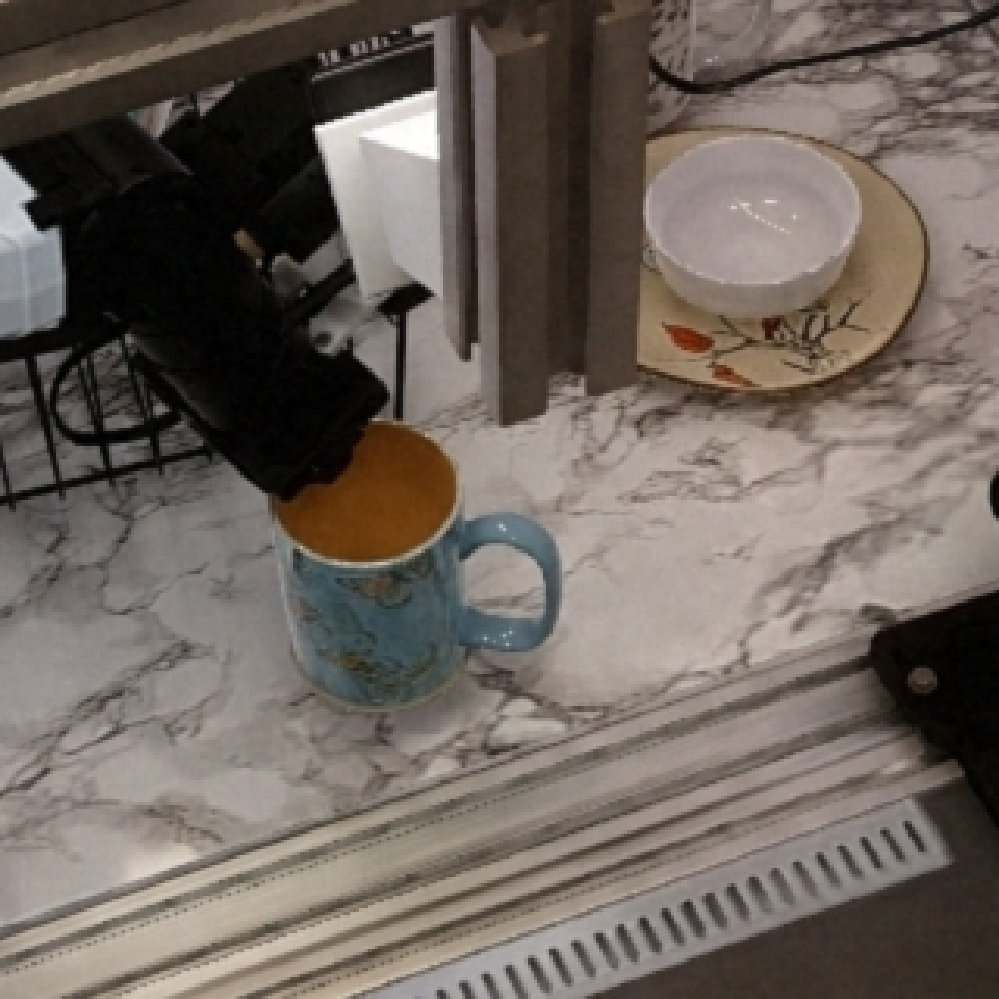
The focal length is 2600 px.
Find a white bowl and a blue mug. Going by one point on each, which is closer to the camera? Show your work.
White bowl: pixel (788, 251), depth ≈ 139.0 cm
Blue mug: pixel (401, 547), depth ≈ 122.7 cm
Comparison: 122.7 < 139.0
Closer to the camera: blue mug
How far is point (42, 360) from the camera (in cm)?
142.6
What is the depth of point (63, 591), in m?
1.323
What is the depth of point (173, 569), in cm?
132.5
